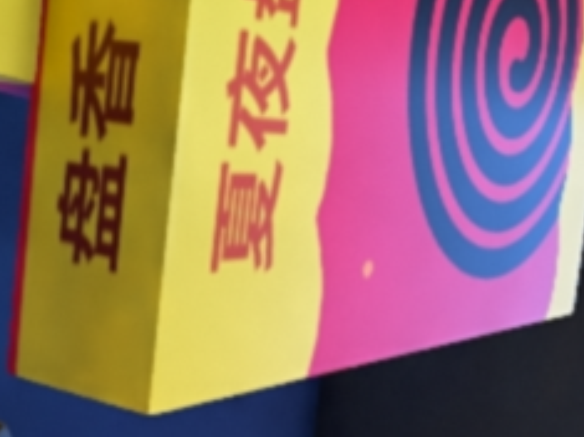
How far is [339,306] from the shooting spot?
0.171m

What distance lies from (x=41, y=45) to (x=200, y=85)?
2.2 cm

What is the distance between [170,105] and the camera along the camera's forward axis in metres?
0.137

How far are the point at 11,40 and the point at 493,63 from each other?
3.39 inches

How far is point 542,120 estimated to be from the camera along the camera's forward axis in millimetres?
222

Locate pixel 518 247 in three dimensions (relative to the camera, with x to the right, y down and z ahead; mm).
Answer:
(41, 5, 221)

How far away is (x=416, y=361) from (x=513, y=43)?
136mm

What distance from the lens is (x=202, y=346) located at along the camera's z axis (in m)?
0.146

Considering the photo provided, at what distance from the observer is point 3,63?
144 mm

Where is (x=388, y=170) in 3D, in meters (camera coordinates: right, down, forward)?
(0.014, -0.007, 0.177)

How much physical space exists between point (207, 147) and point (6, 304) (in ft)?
0.367

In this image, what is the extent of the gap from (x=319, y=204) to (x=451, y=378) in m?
0.166

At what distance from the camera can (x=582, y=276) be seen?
0.978ft

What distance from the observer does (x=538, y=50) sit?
0.215 metres

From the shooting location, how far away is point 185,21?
5.34 inches

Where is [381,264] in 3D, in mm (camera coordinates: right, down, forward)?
(13, 7, 179)

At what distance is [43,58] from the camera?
0.148 metres
